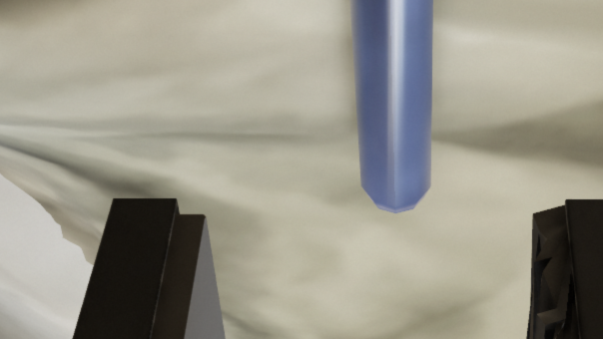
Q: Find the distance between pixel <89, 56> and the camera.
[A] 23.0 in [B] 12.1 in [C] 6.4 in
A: C
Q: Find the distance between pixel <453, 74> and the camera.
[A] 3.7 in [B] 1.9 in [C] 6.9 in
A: C
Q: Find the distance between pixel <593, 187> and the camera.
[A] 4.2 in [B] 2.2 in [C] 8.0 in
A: C
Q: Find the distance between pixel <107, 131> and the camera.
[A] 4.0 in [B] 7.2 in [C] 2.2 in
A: B
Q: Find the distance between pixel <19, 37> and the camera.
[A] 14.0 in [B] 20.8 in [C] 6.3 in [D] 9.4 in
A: C
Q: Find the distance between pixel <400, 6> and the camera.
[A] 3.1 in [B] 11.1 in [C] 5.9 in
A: C
